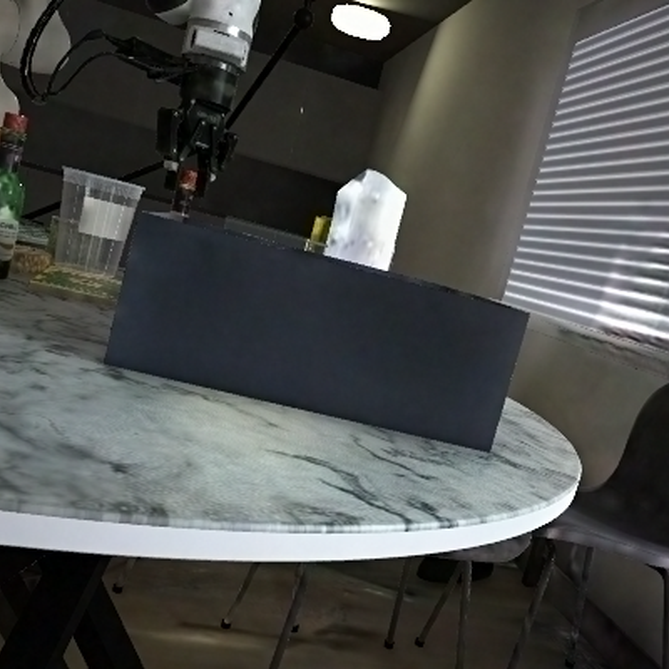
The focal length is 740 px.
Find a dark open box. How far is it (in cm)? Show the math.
Pixel: (457, 353)
Edges: (120, 284), (511, 379)
Size in the image = sqrt((511 - 120)^2 + (379 - 284)^2) = 402 px
Real size: about 30.6 cm
Depth = focal length * real size / size in the image = 740 * 30.6 / 402 = 56.3 cm
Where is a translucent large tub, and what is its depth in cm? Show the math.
Pixel: (86, 231)
Edges: (60, 216), (128, 233)
Size in the image = sqrt((128 - 60)^2 + (233 - 216)^2) = 70 px
Real size: about 9.5 cm
Depth = focal length * real size / size in the image = 740 * 9.5 / 70 = 100.4 cm
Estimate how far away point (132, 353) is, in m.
0.55
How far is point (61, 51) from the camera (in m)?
1.35
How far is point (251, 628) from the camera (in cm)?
167.5
